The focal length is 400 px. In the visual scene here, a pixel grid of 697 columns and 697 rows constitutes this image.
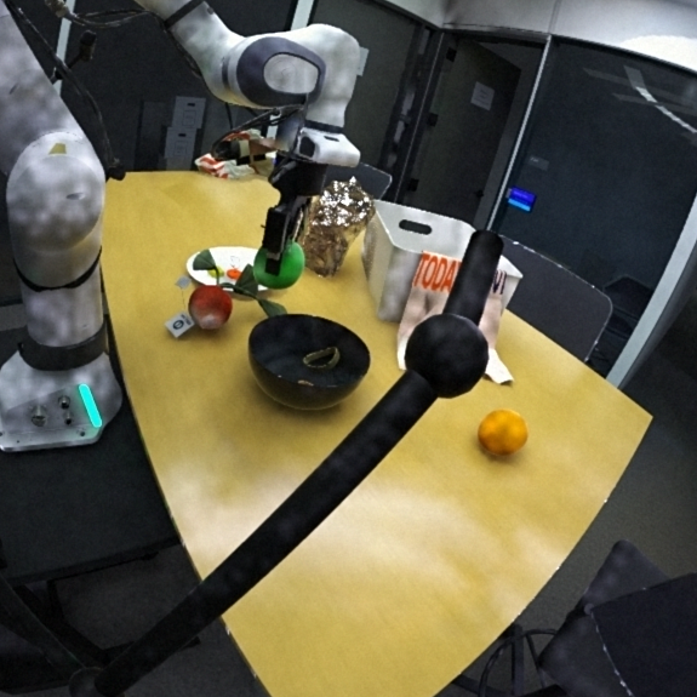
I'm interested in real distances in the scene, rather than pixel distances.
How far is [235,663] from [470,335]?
1318mm

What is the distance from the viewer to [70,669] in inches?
5.11

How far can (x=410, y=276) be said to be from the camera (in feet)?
2.388

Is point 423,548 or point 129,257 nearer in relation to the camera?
point 423,548

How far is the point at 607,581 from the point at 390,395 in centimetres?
90.3

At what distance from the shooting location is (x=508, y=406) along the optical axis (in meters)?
0.642

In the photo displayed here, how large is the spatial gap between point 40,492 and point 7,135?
1.397ft

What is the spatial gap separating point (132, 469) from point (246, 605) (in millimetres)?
263

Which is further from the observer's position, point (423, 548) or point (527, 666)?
point (527, 666)

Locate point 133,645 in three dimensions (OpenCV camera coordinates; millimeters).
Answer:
(-98, 138, 128)

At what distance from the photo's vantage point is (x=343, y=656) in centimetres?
27.6

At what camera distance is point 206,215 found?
1088 millimetres

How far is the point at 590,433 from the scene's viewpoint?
0.625 metres

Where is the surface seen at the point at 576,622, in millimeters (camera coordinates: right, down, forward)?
(444, 548, 562)

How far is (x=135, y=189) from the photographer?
1.182m

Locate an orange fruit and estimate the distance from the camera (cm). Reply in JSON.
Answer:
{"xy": [497, 428], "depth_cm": 51.1}

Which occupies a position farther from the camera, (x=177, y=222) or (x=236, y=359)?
(x=177, y=222)

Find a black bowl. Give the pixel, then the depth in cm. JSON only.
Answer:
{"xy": [290, 333], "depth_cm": 61.4}

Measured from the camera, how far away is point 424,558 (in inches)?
14.94

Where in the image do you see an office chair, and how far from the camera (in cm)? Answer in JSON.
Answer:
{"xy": [611, 653], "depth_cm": 42.7}

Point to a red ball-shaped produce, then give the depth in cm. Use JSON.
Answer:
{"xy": [209, 300], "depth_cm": 57.9}
